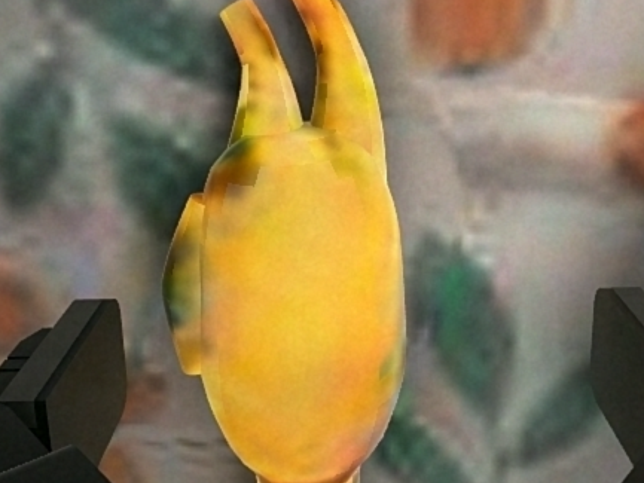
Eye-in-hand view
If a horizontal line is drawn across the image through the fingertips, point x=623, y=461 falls below it.
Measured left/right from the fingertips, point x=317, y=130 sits 7 mm to the left.
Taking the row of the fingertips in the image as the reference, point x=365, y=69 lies above it.
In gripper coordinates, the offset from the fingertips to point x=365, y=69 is 2 mm to the right, 46 mm up and 18 mm forward.
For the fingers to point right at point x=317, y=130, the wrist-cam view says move up.
